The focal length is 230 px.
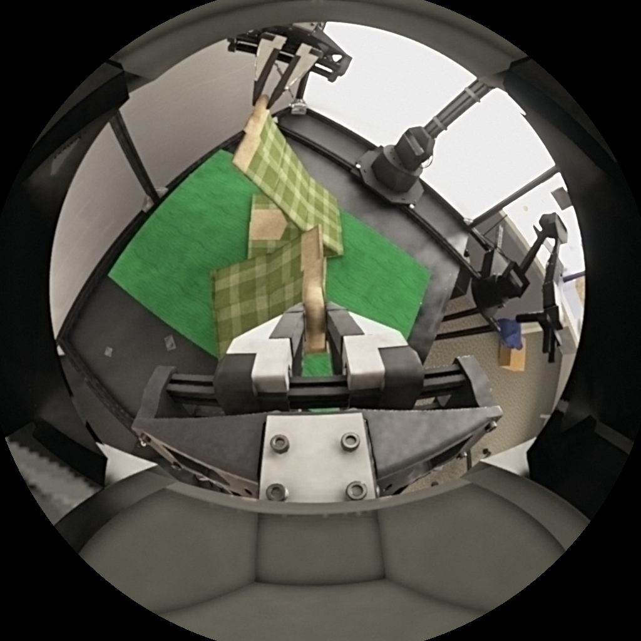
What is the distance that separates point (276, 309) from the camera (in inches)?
9.07

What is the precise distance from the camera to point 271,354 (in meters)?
0.084

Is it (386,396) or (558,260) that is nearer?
(386,396)

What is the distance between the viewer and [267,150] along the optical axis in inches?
9.31

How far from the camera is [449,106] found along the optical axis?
0.297m

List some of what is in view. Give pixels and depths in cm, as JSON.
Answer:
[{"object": "green plaid cloth", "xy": [309, 226], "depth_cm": 35.1}]

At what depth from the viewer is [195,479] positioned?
12.52 inches

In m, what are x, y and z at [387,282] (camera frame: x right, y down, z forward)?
(0.129, -0.073, 0.428)

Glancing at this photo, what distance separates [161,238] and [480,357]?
6.500 feet

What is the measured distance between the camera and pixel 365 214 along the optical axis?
0.537 m

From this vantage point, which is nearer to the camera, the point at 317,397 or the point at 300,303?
the point at 317,397

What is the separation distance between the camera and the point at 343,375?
9.1cm

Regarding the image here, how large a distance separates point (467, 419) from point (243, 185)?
489 millimetres

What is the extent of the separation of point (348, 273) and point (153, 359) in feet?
1.354

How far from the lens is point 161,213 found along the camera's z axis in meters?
0.341

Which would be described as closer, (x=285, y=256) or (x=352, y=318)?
(x=352, y=318)

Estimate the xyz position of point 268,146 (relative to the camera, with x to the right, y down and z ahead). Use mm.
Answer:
(-68, -225, 236)

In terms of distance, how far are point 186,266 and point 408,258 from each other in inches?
16.88
